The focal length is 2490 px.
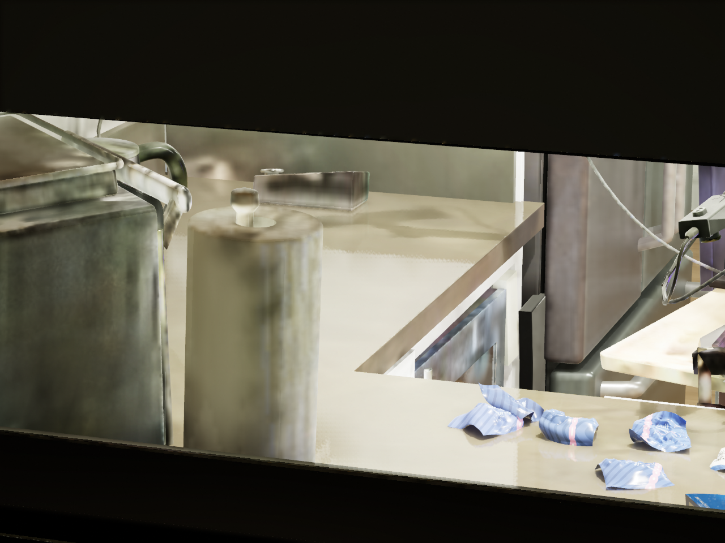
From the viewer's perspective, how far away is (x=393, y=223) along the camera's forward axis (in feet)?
12.230

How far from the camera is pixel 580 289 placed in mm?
3913

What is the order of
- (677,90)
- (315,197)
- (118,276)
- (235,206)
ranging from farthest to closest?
(315,197), (118,276), (235,206), (677,90)

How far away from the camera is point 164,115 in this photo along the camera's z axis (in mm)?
2307

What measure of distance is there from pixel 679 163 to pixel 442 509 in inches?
15.82

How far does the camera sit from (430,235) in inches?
144.19

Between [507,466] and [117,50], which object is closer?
[117,50]

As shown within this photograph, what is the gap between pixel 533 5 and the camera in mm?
2169

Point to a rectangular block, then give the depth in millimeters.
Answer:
[304, 190], 3812 millimeters

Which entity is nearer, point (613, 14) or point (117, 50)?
point (613, 14)

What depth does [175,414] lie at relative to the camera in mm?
2849

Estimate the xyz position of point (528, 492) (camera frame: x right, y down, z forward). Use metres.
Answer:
(0.151, 0.201, 2.263)

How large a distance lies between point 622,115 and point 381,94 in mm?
221

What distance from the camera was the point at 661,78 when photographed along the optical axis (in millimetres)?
2149

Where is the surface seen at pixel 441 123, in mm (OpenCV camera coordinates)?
(70, -132, 2222)

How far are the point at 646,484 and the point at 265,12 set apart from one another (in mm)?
706

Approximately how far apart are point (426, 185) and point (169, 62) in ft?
5.344

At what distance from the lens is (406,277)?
3433mm
